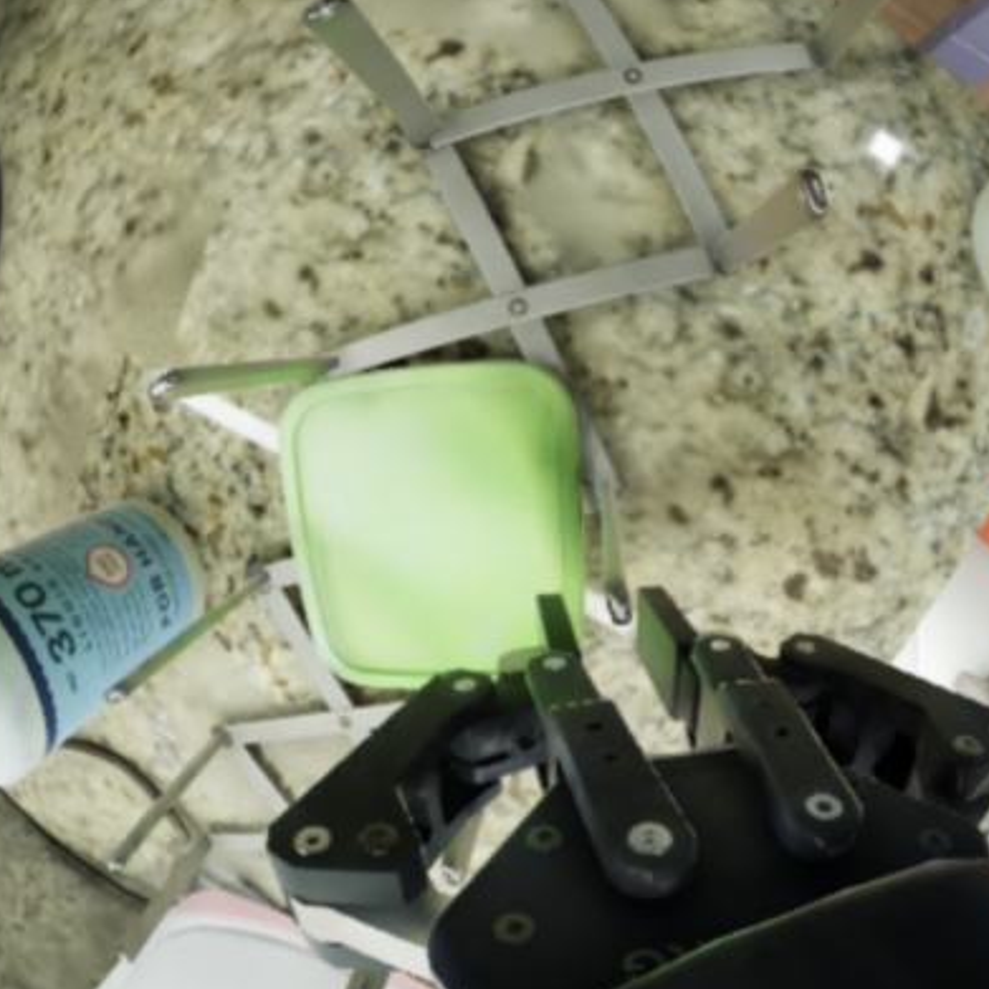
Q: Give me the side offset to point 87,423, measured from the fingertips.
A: 8.0 inches to the left
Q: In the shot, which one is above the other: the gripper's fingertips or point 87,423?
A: point 87,423
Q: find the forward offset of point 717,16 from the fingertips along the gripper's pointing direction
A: 1.5 inches
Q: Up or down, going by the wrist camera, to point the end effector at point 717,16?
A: up
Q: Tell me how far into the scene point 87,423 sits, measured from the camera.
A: 8.6 inches
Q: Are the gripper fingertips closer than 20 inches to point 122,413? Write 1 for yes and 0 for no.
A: 1
